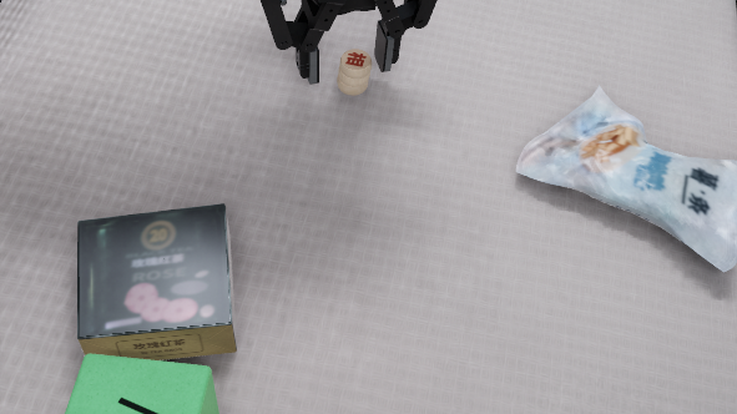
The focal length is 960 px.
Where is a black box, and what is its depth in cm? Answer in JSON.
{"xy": [146, 271], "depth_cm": 59.3}
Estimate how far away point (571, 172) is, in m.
0.70
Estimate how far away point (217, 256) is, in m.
0.61
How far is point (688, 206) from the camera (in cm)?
69.6
